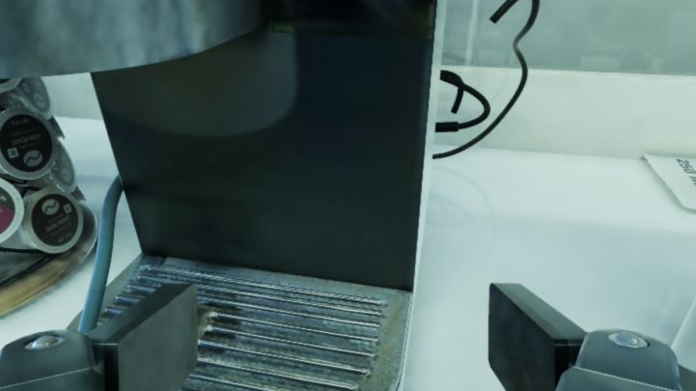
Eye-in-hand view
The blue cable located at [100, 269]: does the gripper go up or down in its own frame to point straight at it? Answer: Down
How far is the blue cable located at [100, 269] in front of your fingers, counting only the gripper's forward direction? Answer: 13.6 cm
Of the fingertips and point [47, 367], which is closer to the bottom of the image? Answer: Point [47, 367]
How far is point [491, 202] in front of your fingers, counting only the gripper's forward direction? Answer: 34.5 cm
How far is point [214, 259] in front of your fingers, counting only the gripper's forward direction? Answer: 18.9 cm
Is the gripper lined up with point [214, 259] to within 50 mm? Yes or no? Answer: No
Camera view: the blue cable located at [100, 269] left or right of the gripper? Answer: Left
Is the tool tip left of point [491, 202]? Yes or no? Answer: Yes
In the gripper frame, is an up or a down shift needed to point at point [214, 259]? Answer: Down
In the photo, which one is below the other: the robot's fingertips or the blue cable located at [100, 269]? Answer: The robot's fingertips
